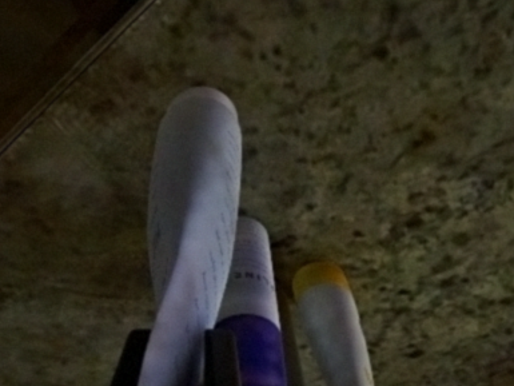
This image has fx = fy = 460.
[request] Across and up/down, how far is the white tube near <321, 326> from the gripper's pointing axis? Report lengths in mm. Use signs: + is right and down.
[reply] (65, 53)
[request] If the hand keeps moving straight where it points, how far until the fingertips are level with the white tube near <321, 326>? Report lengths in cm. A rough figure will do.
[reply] 13
